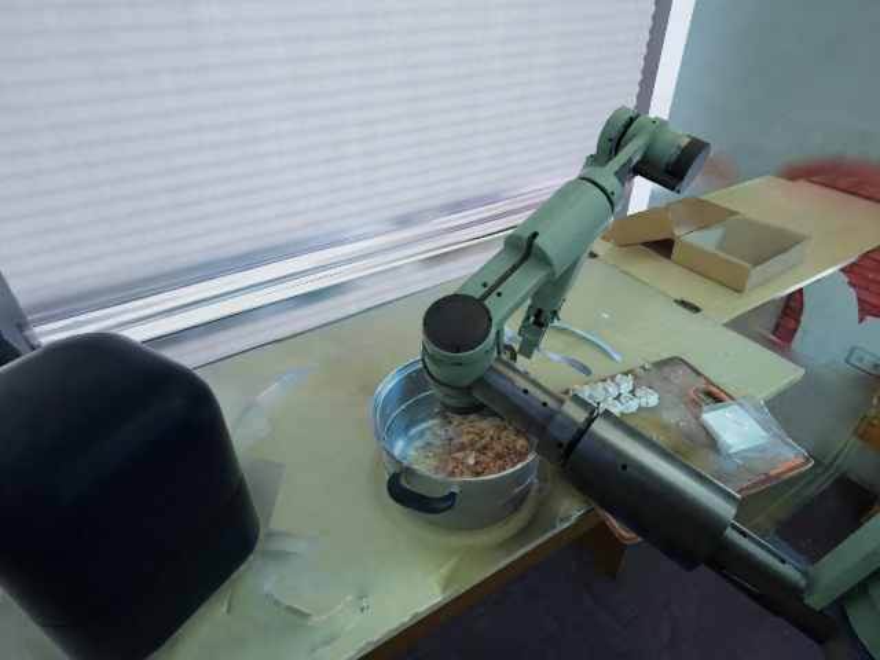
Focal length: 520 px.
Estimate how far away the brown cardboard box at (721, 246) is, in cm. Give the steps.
Physical size ≈ 26.5 cm
Edges: (686, 234), (786, 268)
Apparent size = √((786 − 686)² + (268 − 234)²) = 106 px
Depth = focal length × physical size ÷ apparent size = 520 × 26.5 ÷ 106 = 130.0 cm
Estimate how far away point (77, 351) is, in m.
0.59
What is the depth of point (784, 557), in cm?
38.9
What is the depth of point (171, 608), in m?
0.60
